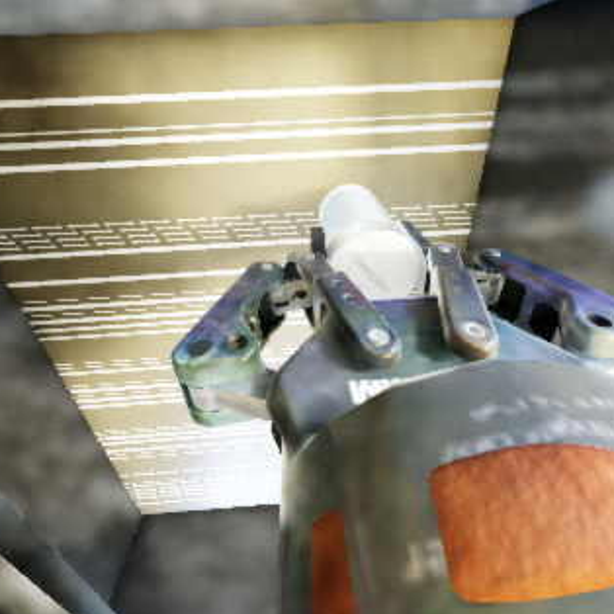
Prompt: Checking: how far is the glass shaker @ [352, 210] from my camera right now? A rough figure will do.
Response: approx. 15 centimetres

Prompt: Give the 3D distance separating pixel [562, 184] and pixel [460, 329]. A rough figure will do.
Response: approx. 13 centimetres

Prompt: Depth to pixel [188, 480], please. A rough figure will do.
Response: approx. 42 centimetres

